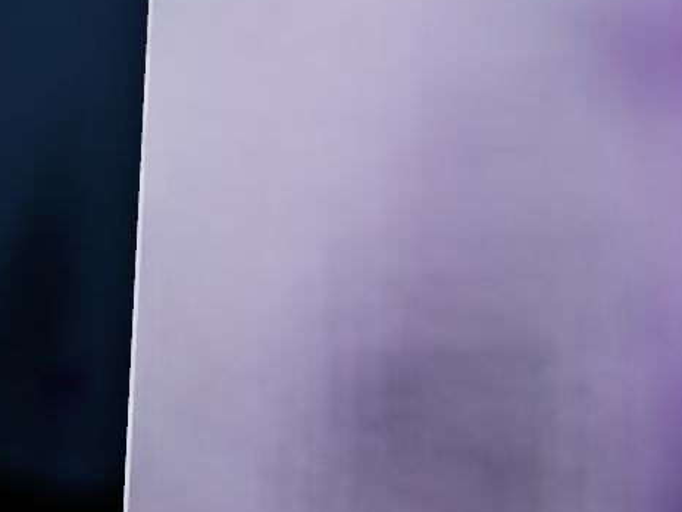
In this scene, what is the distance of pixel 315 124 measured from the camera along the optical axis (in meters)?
0.12

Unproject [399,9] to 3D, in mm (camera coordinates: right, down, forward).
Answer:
(6, -27, 121)

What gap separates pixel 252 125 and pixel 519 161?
2.9 centimetres

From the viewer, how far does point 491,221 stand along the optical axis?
0.381ft

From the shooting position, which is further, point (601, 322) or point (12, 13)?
point (12, 13)

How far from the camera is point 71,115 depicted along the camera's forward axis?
134 mm

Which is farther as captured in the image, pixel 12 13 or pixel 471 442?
pixel 12 13

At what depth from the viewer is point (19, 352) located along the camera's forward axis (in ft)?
0.42

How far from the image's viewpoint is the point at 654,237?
0.12 metres

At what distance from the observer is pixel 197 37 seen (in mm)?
122

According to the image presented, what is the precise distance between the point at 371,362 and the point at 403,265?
0.01 metres

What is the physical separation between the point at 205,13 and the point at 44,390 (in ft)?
0.15

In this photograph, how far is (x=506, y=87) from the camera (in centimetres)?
11.9

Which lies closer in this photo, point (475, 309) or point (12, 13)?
point (475, 309)

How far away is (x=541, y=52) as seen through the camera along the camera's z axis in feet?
0.39

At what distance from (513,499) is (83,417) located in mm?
51

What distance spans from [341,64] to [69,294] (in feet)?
0.14

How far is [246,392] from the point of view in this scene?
11.4 cm

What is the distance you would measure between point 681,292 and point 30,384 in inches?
2.92

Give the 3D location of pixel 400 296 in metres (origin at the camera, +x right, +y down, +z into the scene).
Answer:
(0.006, 0.004, 0.115)

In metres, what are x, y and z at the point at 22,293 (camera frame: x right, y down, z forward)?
(-0.037, 0.004, 0.130)
